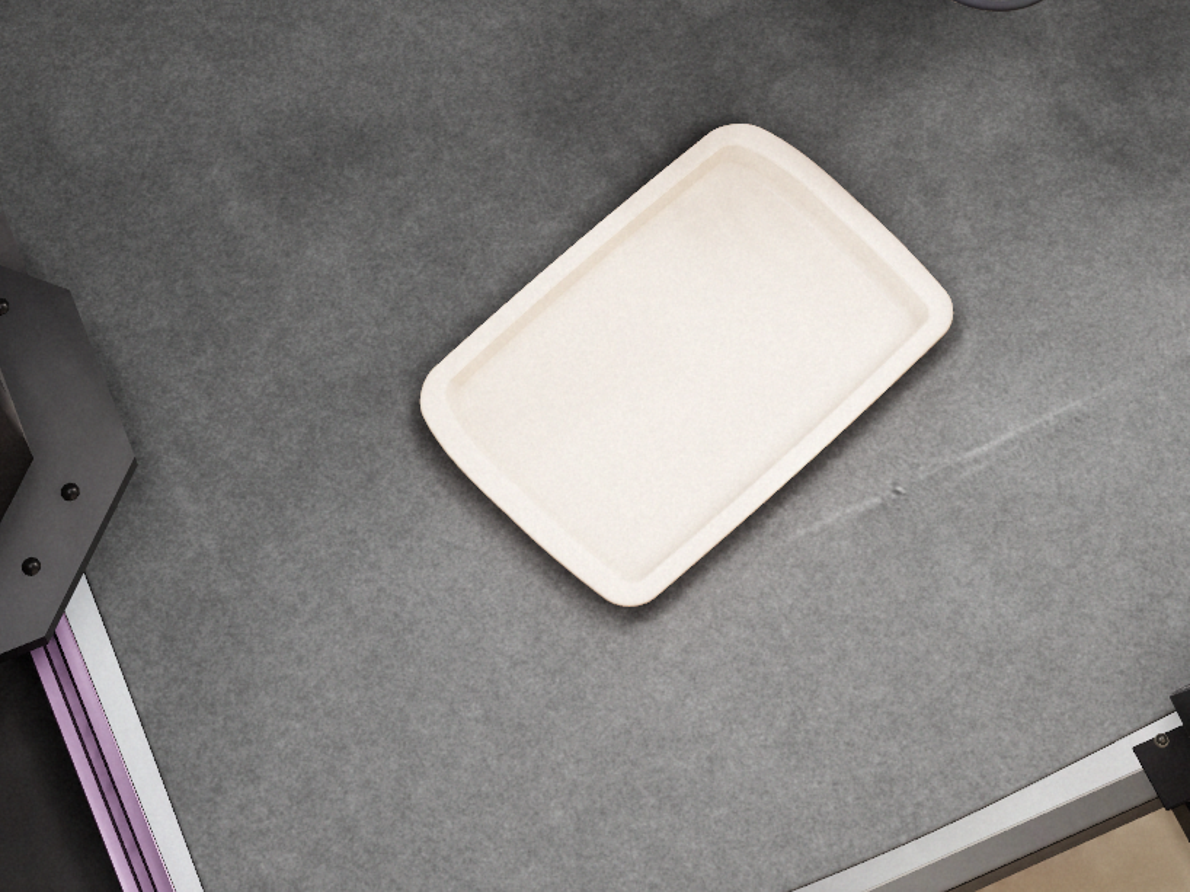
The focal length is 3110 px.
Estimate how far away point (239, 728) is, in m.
1.28
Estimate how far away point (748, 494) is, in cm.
130.4
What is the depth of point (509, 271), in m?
1.37
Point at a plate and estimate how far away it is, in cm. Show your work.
Pixel: (569, 387)
Edges: (508, 516), (857, 202)
Span in pixels = sqrt((857 - 508)^2 + (516 - 202)^2) = 469 px
True span ≈ 21.1 cm
Depth = focal length * true span / span in pixels = 3110 * 21.1 / 469 = 139.9 cm
